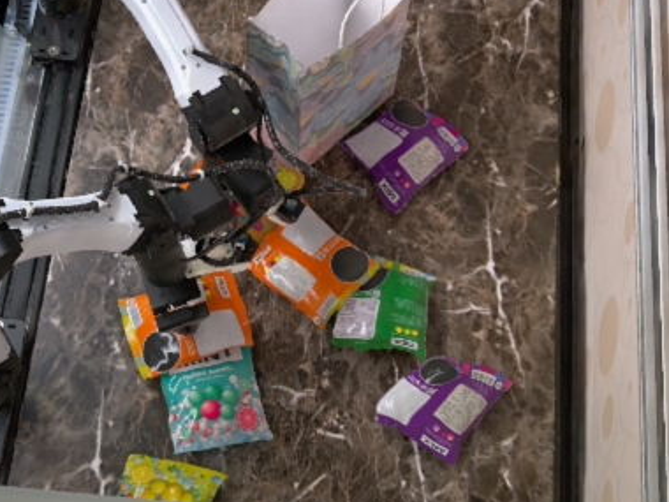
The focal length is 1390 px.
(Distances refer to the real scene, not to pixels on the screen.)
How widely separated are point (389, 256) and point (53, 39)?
59.0cm

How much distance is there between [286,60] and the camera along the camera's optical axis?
1.81 metres

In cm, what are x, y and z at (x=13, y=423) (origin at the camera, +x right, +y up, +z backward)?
(-41.7, -22.4, -182.8)

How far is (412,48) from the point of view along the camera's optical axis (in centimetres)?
211.1

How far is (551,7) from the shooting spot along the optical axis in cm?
215.9

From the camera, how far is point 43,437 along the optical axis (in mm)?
1822

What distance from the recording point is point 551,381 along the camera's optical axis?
1.90 meters

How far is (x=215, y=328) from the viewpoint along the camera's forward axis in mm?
1847

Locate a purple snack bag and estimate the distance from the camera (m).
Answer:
(433, 411), 1.828 m

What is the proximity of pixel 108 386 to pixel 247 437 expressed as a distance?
0.20 metres

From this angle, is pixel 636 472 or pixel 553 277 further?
pixel 553 277

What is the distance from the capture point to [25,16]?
209.3 centimetres

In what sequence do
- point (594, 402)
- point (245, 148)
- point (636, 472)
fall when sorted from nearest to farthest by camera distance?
point (636, 472) < point (245, 148) < point (594, 402)

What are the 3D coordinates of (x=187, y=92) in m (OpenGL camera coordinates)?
(-0.177, 0.191, -1.681)

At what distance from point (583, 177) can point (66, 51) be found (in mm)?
786

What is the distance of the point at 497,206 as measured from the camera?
2005mm

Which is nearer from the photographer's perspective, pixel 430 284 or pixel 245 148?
pixel 245 148

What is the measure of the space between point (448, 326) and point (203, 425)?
36.7 cm

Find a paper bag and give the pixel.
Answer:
[316, 55]

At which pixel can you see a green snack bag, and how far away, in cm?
(391, 310), 187.4 cm
